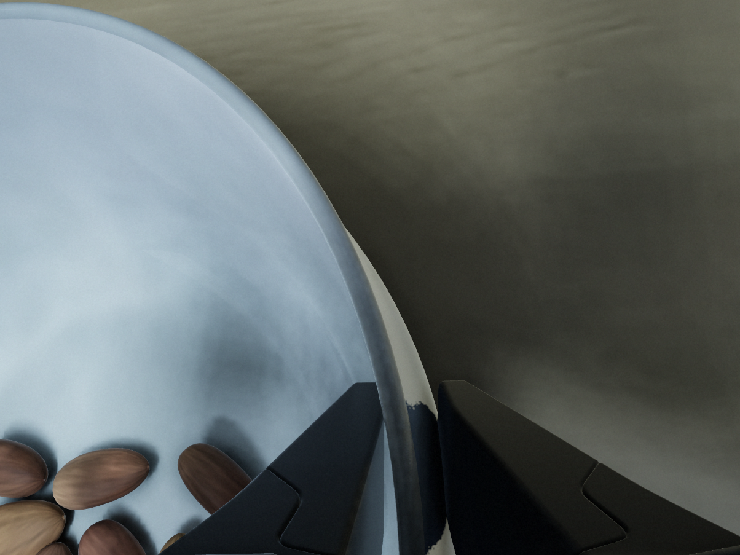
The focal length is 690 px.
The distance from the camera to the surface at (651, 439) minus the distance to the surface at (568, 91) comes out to -28 millimetres.
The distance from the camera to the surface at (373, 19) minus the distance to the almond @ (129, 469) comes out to 51 millimetres.
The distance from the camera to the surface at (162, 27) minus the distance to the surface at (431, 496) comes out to 138 millimetres.
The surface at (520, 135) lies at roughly 176 millimetres from the camera.
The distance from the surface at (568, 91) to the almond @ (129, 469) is 138 millimetres.
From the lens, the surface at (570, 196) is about 167 millimetres away.
